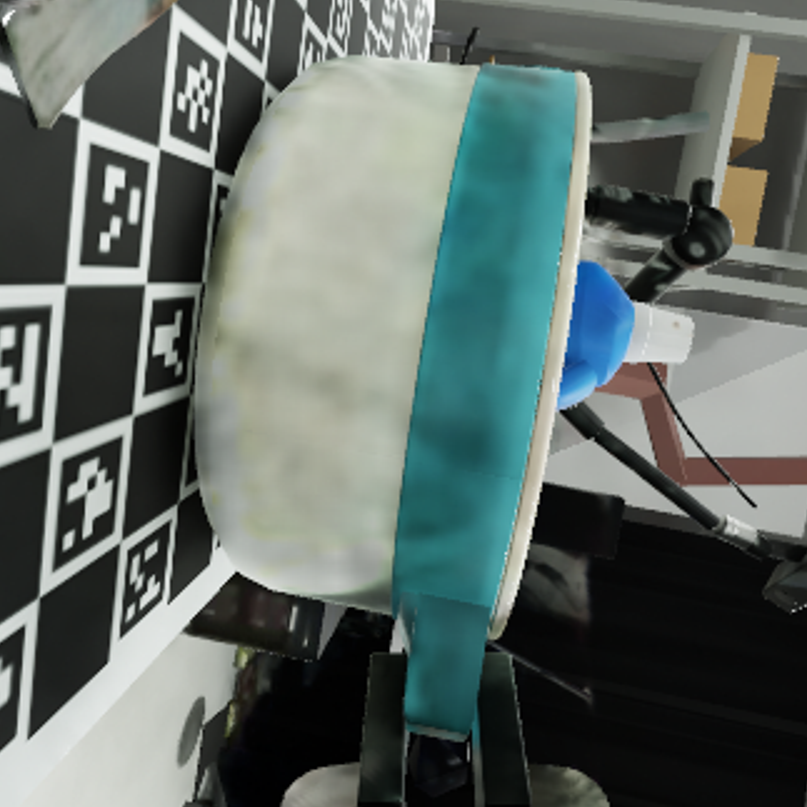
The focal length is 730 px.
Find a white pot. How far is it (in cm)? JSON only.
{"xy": [401, 203], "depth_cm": 11.5}
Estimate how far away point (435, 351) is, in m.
0.110
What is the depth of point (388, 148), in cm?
12.0
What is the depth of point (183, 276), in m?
0.121
